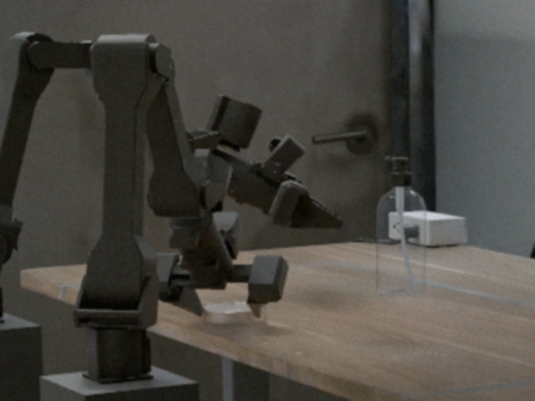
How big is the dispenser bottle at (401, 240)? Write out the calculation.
Real size ≈ 15.4 cm
Edge pixels: (401, 186), (401, 297)
Size in the image = 297 - 186 = 111 px
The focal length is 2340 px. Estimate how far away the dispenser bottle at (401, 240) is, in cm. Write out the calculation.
Depth = focal length · real size / size in the image = 2340 · 15.4 / 111 = 324.6 cm
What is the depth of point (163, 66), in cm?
271.3
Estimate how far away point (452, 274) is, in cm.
347.4
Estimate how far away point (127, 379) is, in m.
2.66
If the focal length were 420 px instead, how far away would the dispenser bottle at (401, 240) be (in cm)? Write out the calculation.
Depth = focal length · real size / size in the image = 420 · 15.4 / 111 = 58.3 cm
